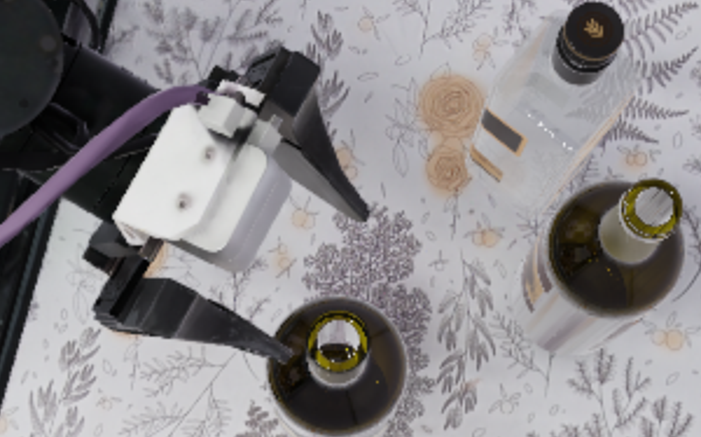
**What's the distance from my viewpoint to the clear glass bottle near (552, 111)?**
0.917 meters

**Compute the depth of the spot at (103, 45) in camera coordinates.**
1.142 meters

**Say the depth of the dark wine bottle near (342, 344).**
1.078 meters

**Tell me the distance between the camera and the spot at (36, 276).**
1.112 meters

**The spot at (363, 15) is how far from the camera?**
1.136 meters

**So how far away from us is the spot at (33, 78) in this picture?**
0.608 meters

